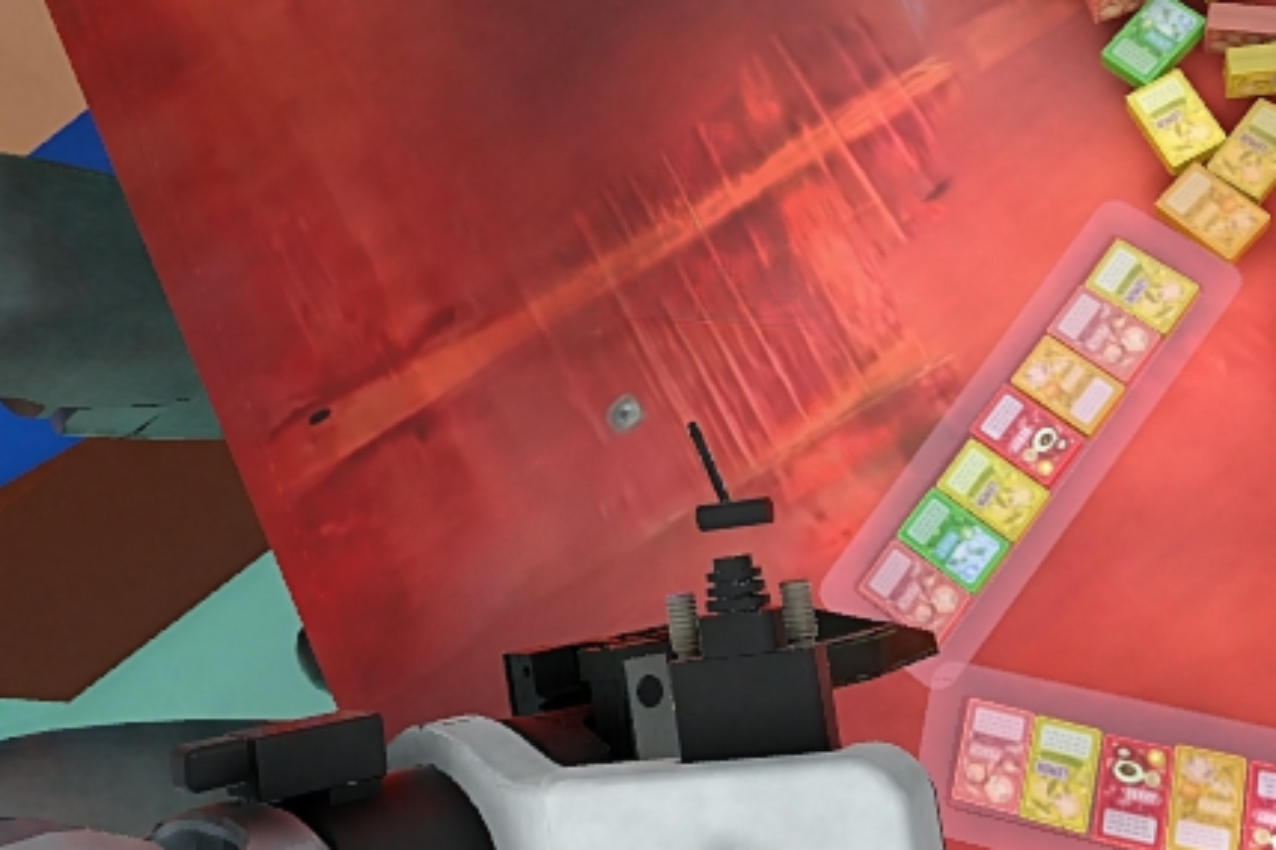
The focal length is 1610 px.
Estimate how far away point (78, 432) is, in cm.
66.1
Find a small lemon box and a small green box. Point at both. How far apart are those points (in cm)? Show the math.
Small lemon box: pixel (1179, 105), depth ~ 44.5 cm
Small green box: pixel (1170, 31), depth ~ 45.2 cm
Difference in the image plane ~ 2.2 cm
Depth difference = 45.2 - 44.5 = 0.7 cm
Distance = sqrt(difference in the image plane**2 + depth difference**2) = sqrt(2.2**2 + 0.7**2) = 2.3 cm
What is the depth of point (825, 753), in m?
0.22
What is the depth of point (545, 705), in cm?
29.2
